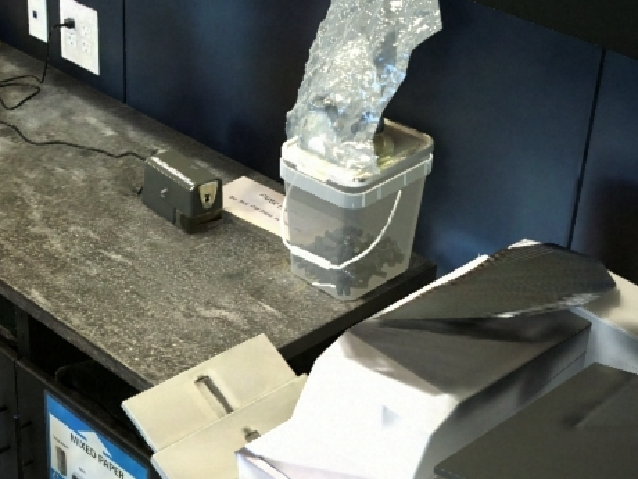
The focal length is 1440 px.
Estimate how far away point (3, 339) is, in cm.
276.2
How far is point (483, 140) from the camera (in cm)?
244.0
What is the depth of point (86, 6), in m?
3.157
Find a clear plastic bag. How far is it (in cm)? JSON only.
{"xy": [336, 132], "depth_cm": 241.6}
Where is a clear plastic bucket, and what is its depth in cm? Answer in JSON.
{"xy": [341, 232], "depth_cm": 243.3}
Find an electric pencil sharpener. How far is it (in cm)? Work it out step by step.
Location: (179, 199)
Edge pixels: (144, 167), (221, 217)
Apparent size = √((221 - 144)² + (217 - 167)²) = 92 px
Actual size ≈ 18.0 cm
Distance from the camera = focal length · actual size / apparent size = 1440 · 18.0 / 92 = 281.7 cm
